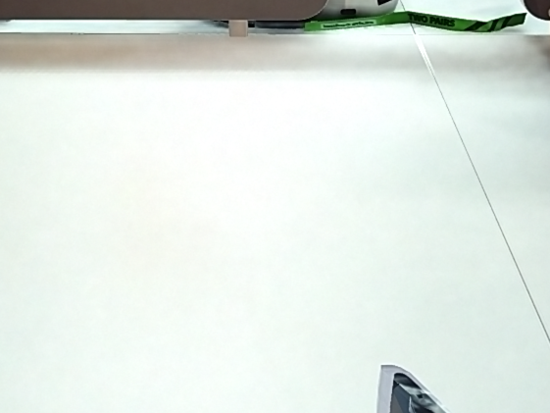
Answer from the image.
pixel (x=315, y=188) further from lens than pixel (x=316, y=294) yes
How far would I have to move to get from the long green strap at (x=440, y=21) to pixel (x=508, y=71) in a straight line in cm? 13.0cm
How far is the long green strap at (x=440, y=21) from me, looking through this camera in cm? 71.4cm
